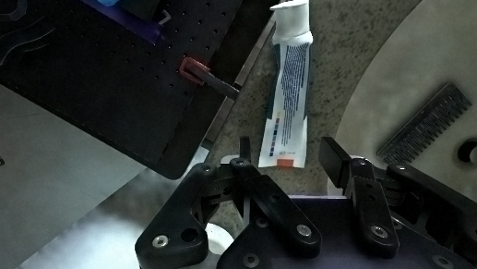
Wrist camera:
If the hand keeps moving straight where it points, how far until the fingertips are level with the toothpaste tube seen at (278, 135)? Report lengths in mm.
53 mm.
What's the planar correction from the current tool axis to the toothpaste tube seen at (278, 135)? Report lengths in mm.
5 mm right; 14 mm down.
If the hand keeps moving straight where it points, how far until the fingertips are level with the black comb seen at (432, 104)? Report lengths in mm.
172 mm.
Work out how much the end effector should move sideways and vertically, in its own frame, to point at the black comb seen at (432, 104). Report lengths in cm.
26.2 cm right; 1.4 cm down.
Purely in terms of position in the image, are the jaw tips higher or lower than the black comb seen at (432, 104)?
Lower.
